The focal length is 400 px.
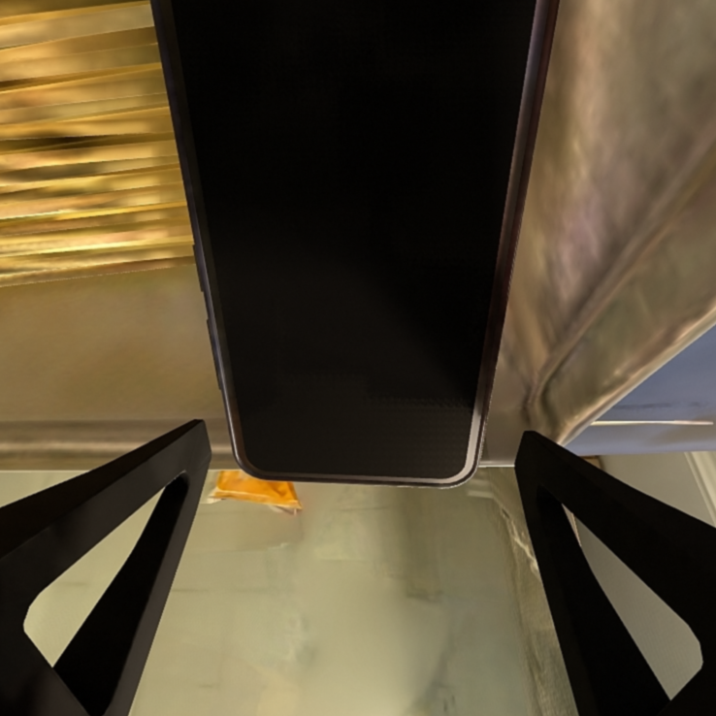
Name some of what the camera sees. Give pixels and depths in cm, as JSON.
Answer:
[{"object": "thin stick", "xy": [65, 222], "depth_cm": 13.3}]

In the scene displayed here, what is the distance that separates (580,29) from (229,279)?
0.10 meters

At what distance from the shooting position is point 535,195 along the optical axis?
0.374 feet

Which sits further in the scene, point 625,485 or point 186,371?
point 186,371

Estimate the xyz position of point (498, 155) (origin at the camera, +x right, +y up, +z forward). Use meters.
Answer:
(0.030, 0.043, 0.085)

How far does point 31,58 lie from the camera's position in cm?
10.3

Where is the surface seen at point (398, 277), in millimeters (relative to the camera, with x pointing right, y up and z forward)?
(10, 20, 99)

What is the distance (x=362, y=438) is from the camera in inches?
4.78

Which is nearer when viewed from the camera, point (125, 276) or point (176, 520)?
point (176, 520)

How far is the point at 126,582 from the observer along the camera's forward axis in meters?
0.09

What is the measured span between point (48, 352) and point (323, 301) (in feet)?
0.42

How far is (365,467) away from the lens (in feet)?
0.41

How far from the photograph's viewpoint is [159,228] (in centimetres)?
13.3

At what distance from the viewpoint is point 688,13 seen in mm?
59

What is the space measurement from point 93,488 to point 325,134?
83 millimetres

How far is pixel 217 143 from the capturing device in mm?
87

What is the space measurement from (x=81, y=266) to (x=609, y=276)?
6.54 inches

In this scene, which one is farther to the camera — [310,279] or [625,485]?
[310,279]
